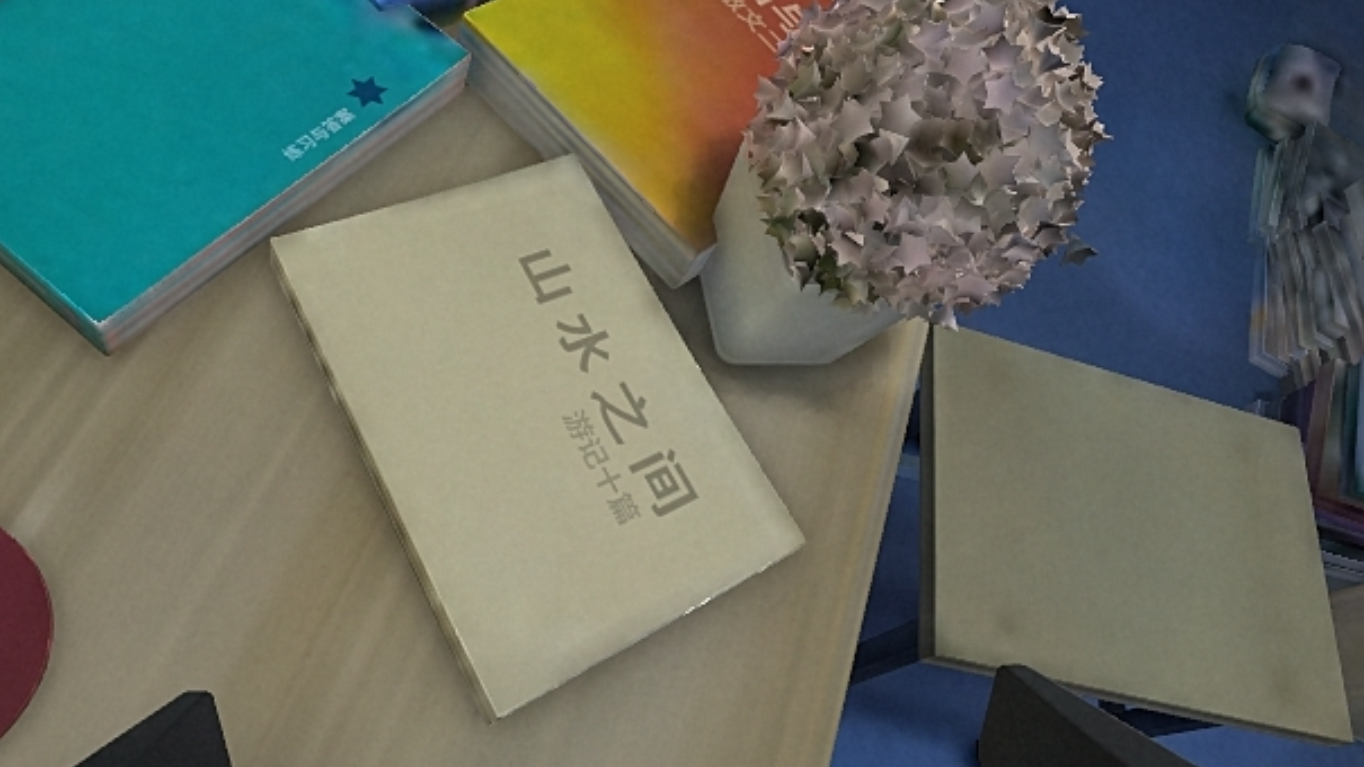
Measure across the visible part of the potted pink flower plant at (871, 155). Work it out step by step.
Physical size ≈ 13.5 cm
Opposite edges: (721, 194), (1097, 98)
Size in pixels = sqrt((1097 - 721)^2 + (194 - 98)^2) = 388 px
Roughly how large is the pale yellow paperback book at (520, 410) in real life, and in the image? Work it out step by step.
Physical size ≈ 19.2 cm
Opposite edges: (403, 203), (647, 636)
Size in pixels = sqrt((647 - 403)^2 + (636 - 203)^2) = 497 px
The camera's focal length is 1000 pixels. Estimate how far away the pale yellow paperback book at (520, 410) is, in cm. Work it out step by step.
Distance = focal length * physical size / size in pixels = 1000 * 19.2 / 497 = 38.6 cm
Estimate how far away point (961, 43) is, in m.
0.30
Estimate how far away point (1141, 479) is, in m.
0.87
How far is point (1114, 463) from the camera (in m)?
0.87
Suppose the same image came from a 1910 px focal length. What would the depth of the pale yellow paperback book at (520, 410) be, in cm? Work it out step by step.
Distance = focal length * physical size / size in pixels = 1910 * 19.2 / 497 = 73.8 cm
